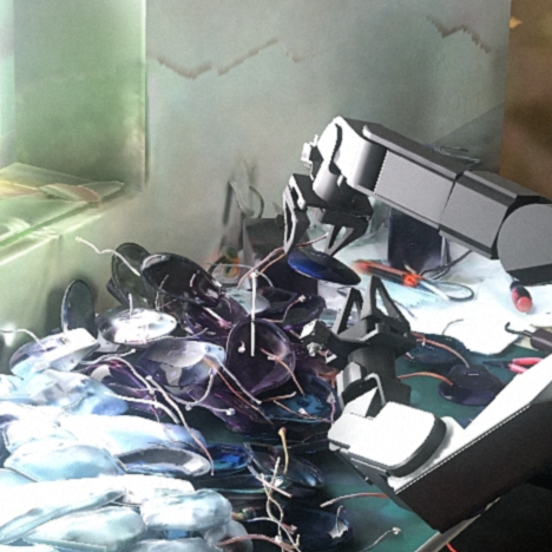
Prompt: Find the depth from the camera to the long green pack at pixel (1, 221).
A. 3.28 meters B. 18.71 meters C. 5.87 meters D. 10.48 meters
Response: A.

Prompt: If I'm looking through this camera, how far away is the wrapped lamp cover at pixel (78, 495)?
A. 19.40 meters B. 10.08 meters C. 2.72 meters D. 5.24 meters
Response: C.

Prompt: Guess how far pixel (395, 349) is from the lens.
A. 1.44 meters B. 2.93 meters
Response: B.

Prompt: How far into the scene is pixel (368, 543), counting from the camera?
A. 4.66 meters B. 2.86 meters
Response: B.

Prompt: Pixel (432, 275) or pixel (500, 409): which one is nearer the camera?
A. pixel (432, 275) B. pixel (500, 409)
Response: B.

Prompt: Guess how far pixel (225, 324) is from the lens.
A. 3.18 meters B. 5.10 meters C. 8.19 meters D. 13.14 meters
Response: A.

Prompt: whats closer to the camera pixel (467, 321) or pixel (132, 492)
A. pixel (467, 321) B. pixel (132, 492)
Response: B.

